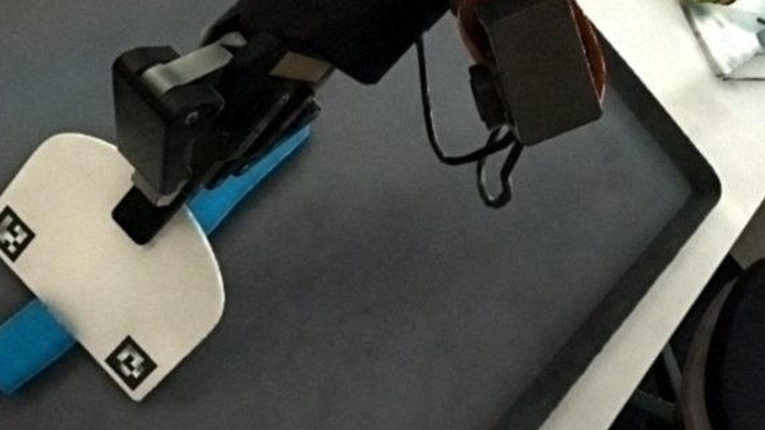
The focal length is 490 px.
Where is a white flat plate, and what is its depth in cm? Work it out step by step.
Location: (132, 285)
Opposite edges: (27, 160), (197, 343)
Size in the image = √((197 - 27)² + (343 - 160)²) = 250 px
Actual size ≈ 11.9 cm
Distance = focal length · actual size / size in the image = 490 · 11.9 / 250 = 23.3 cm
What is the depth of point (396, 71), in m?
0.405
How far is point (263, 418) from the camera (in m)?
0.270
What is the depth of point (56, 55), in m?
0.306
